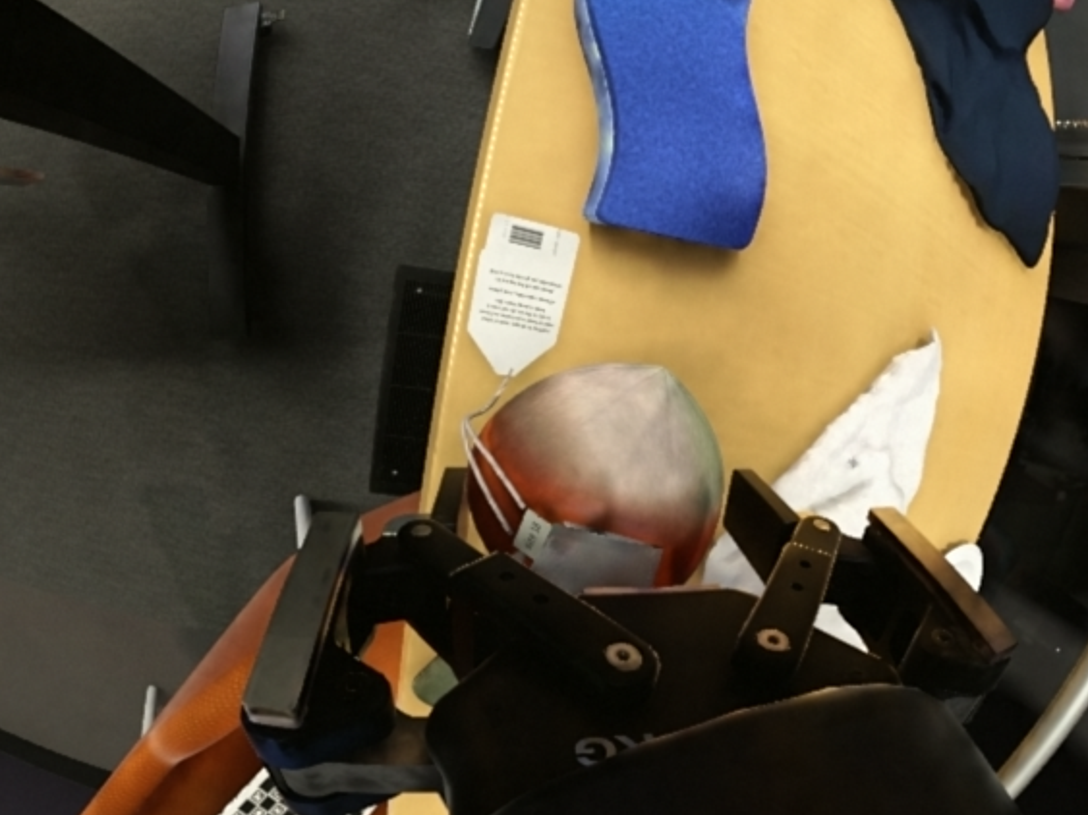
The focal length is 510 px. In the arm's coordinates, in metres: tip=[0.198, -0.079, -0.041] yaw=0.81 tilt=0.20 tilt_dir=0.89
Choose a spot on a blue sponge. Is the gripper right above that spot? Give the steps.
Blue sponge: at (673, 172)
Where the gripper would land: (578, 456)
Offset right in the picture ≈ 0.023 m
Offset up in the picture ≈ 0.103 m
Picture right, in the arm's axes = (cos(yaw), sin(yaw)) = (cos(0.81), sin(0.81)) = (0.689, 0.724)
Picture up, in the arm's axes = (-sin(yaw), cos(yaw)) = (-0.724, 0.689)
Move = offset right * picture right + offset up * picture up = 0.023 * (0.689, 0.724) + 0.103 * (-0.724, 0.689) = (-0.059, 0.088) m
Target = tip + move = (0.198, -0.079) + (-0.059, 0.088) = (0.139, 0.009) m
Length of the move = sqrt((-0.059)^2 + 0.088^2) = 0.106 m
Lined up (within 0.02 m)? 0.106 >= 0.02, so no
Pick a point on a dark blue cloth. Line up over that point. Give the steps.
Dark blue cloth: at (988, 114)
Where the gripper would land: (578, 456)
Offset right in the picture ≈ 0.258 m
Offset up in the picture ≈ 0.197 m
Picture right, in the arm's axes = (cos(yaw), sin(yaw)) = (cos(0.81), sin(0.81)) = (0.689, 0.724)
Picture up, in the arm's axes = (-sin(yaw), cos(yaw)) = (-0.724, 0.689)
Move = offset right * picture right + offset up * picture up = 0.258 * (0.689, 0.724) + 0.197 * (-0.724, 0.689) = (0.035, 0.323) m
Target = tip + move = (0.198, -0.079) + (0.035, 0.323) = (0.233, 0.244) m
Length of the move = sqrt(0.035^2 + 0.323^2) = 0.325 m
Lined up before moving (within 0.02 m)? 0.325 >= 0.02, so no
